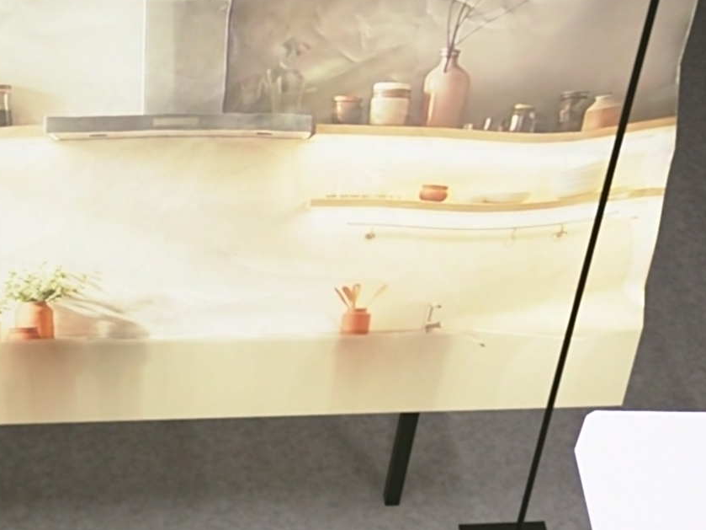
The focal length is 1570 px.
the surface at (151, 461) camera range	4.27 metres
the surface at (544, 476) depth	4.40 metres
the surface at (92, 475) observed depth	4.22 metres
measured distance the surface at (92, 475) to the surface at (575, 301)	1.43 metres
